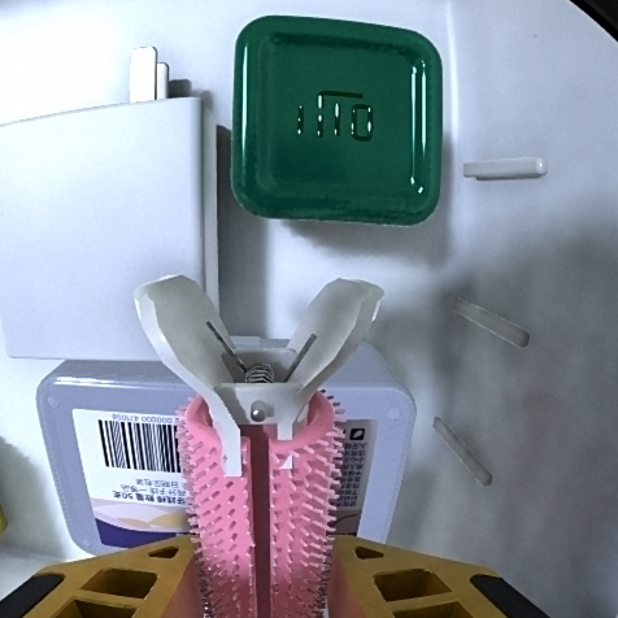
Q1. Say the depth of the green rounded block @ column 356, row 153. Measure in cm. A rough figure will do.
A1. It's 7 cm away.

Q2. How much do the fingers need to go left or right to get in line with the white power adapter @ column 68, row 226? Measure in cm. A rough figure will do.
A2. About 4 cm left.

Q3. In the wrist camera image, what side-to-side and up-down translation aligns the tool tip with the green rounded block @ column 356, row 153? Measure in cm. A rough figure will do.
A3. Shift it 2 cm right and 8 cm up.

Q4. Up-down offset from the TCP line to the white power adapter @ column 68, row 226, per the wrist camera? Measure in cm. A rough figure will do.
A4. Roughly 7 cm up.

